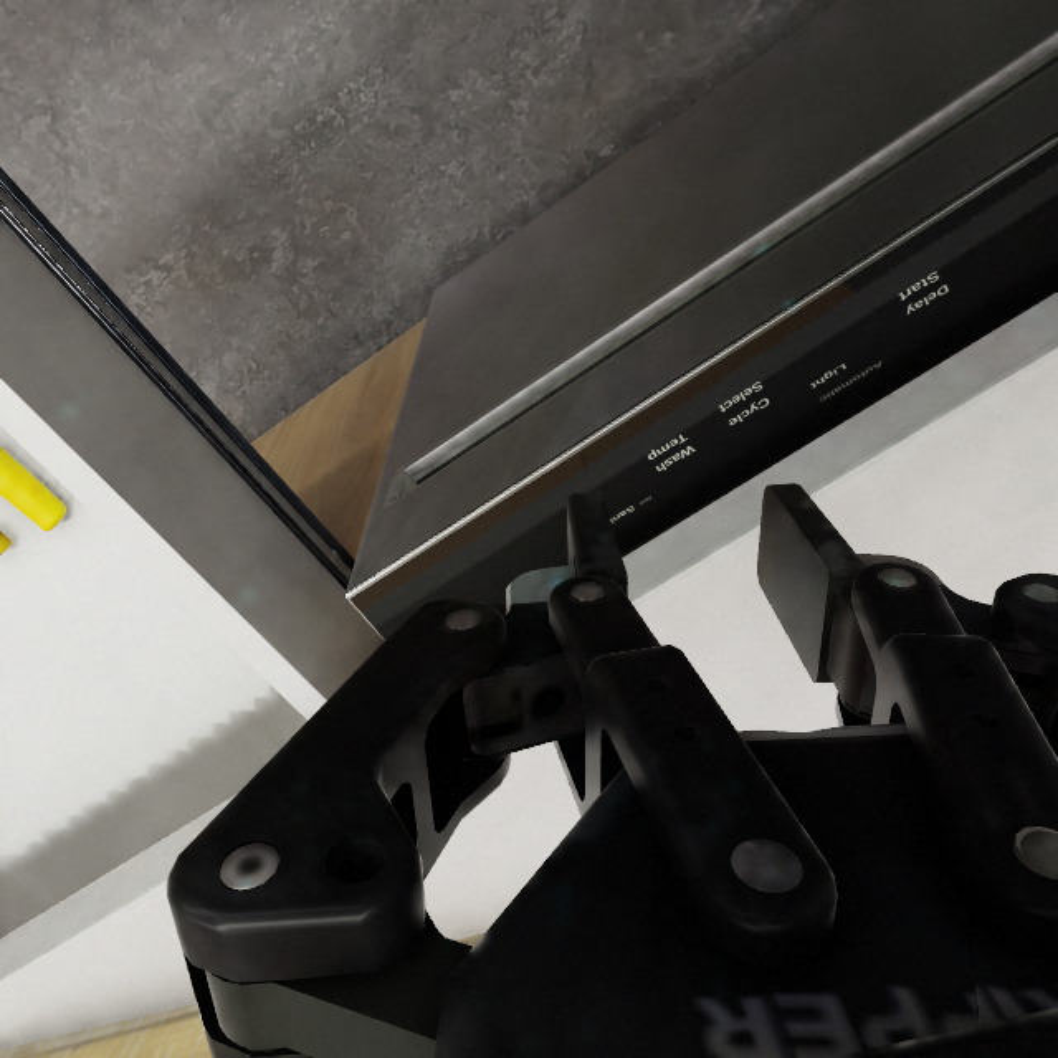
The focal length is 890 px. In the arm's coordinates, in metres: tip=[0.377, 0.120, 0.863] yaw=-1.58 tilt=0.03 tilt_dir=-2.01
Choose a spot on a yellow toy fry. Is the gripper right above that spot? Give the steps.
Yellow toy fry: pixel (37, 501)
Where the gripper would land: (504, 168)
Error right in the picture ≈ -0.243 m
Error up in the picture ≈ -0.082 m
Picture right, in the arm's axes = (cos(yaw), sin(yaw)) = (cos(-1.58), sin(-1.58)) = (-0.009, -1.000)
Picture up, in the arm's axes = (-sin(yaw), cos(yaw)) = (1.000, -0.009)
Move = error right × picture right + error up × picture up = -0.243 × (-0.009, -1.000) + (-0.082) × (1.000, -0.009) = (-0.080, 0.244) m
Target = tip + move = (0.377, 0.120) + (-0.080, 0.244) = (0.297, 0.364) m
Length of the move = √((-0.080)² + 0.244²) = 0.257 m
Lined up (within 0.02 m)? 0.257 ≥ 0.02, so no
